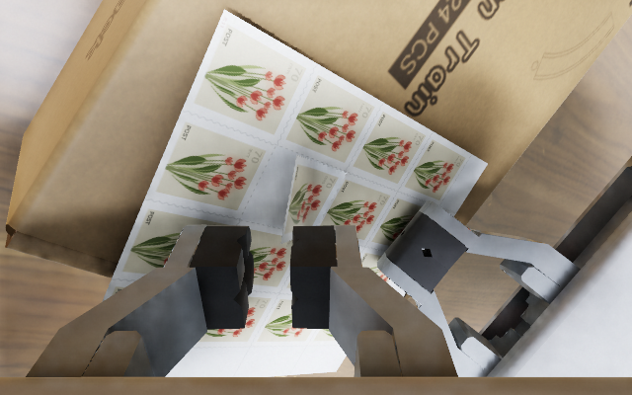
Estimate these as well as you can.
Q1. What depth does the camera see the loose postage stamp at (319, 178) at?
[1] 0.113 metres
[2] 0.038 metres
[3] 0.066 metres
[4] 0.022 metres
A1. [1] 0.113 metres

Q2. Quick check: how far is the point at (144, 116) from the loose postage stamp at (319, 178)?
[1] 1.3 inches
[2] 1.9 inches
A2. [2] 1.9 inches

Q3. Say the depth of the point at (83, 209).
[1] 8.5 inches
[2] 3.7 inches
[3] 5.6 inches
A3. [2] 3.7 inches

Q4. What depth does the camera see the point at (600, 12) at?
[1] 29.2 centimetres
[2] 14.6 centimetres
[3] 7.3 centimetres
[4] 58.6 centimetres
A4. [2] 14.6 centimetres

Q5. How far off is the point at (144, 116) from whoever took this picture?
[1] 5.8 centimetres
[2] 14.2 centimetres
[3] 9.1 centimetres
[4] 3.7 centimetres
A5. [3] 9.1 centimetres

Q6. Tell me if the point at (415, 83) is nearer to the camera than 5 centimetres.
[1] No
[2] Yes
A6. [1] No

